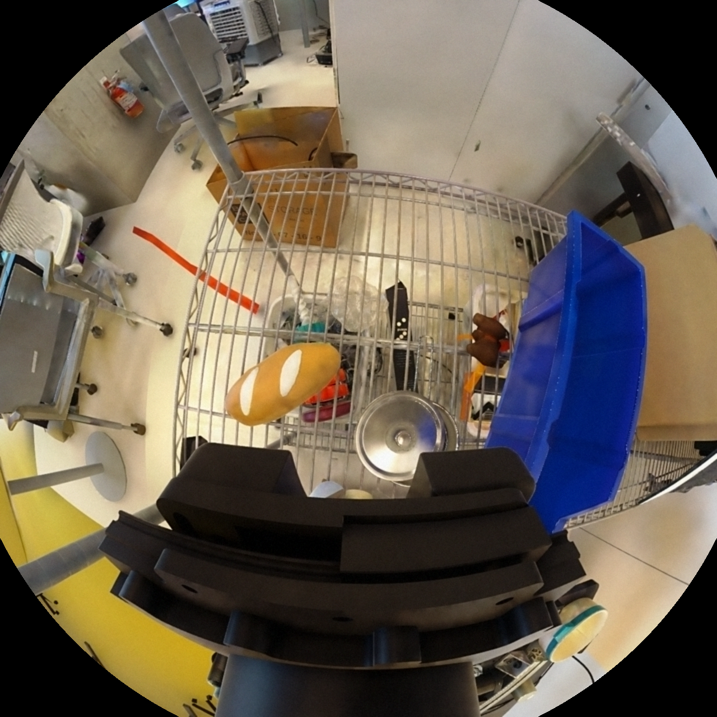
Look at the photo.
The direct distance between the bread loaf toy at (260, 397) and the blue plastic bin at (564, 316) works out to 29.9 cm.
The estimated depth of the bread loaf toy at (260, 397) from the camera is 26.2 cm.
Of the white chair at (73, 236) and the silver lid at (401, 415), the lower depth value goes to the silver lid.
